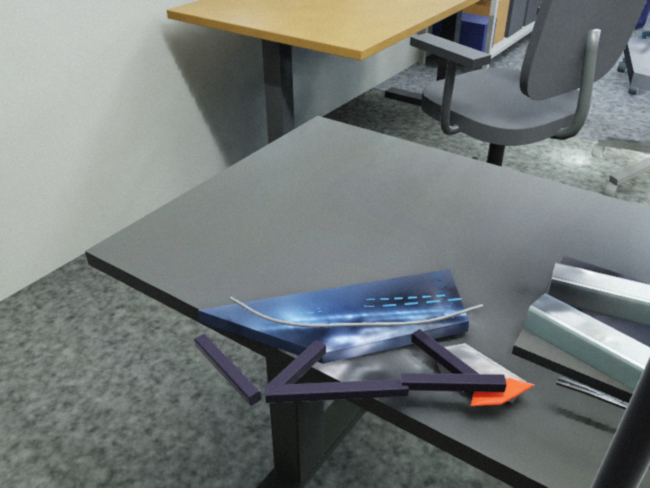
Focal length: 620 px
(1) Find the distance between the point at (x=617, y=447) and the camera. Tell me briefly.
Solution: Around 43.5 cm.
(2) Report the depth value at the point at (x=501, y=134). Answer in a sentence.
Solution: I'd say 184.8 cm.
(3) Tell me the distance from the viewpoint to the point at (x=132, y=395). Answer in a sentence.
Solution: It's about 162.6 cm away.
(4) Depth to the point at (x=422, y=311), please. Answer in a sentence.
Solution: The point at (x=422, y=311) sits about 75.7 cm away.
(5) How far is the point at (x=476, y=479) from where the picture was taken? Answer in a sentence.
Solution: It's 141.4 cm away.
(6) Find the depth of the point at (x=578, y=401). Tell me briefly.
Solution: Looks like 67.1 cm.
